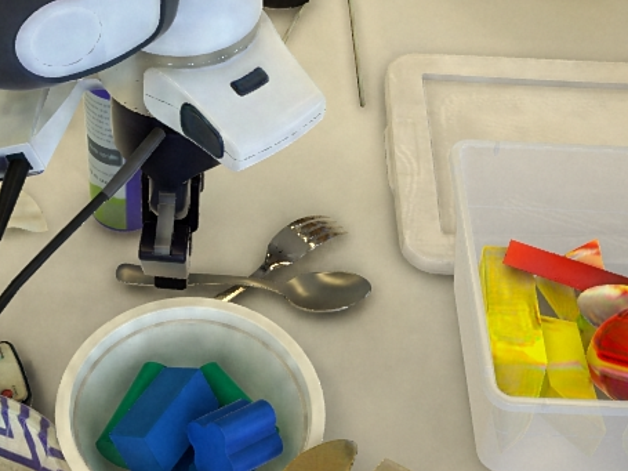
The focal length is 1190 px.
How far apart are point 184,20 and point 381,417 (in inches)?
12.34

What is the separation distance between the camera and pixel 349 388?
30.72 inches

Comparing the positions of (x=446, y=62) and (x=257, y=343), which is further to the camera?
(x=446, y=62)

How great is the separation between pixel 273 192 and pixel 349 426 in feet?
0.663

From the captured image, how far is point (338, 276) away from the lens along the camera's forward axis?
2.717 feet

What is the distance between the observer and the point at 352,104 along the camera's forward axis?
955mm

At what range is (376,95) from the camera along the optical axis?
0.964 meters

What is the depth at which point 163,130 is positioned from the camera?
642mm

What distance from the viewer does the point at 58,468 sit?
2.234 ft

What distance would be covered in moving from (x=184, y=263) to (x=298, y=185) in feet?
0.749

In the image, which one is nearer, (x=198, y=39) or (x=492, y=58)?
(x=198, y=39)

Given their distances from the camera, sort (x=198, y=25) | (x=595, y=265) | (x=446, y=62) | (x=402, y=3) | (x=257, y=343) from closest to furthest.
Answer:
(x=198, y=25), (x=257, y=343), (x=595, y=265), (x=446, y=62), (x=402, y=3)

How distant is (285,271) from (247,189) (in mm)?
80

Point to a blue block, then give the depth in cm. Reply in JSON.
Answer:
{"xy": [173, 402], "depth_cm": 68.5}

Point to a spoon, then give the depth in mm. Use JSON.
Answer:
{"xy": [333, 285], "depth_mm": 827}

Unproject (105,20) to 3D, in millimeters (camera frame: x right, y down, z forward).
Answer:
(-92, -95, 517)

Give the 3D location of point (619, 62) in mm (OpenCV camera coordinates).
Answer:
(251, -143, 996)

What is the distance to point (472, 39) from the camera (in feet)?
3.352

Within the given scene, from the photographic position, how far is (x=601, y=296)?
806 mm
